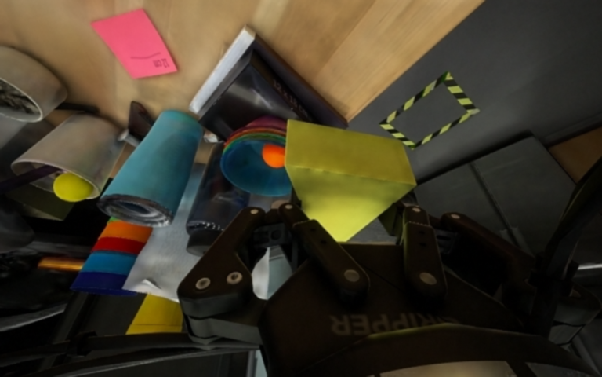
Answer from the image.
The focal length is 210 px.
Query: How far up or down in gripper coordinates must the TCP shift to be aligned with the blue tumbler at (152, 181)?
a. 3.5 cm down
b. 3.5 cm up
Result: a
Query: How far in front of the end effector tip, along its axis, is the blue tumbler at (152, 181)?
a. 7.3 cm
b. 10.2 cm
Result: b
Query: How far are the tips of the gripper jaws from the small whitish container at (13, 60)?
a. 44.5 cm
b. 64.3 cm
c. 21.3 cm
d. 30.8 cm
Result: a
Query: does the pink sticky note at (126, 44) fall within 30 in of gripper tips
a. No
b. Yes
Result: b
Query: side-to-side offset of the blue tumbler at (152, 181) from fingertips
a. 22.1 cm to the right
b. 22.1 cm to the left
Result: b
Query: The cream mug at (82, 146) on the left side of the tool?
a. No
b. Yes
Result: b
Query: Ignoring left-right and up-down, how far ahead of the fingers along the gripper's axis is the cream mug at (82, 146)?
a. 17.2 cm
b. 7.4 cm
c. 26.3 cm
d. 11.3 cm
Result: a
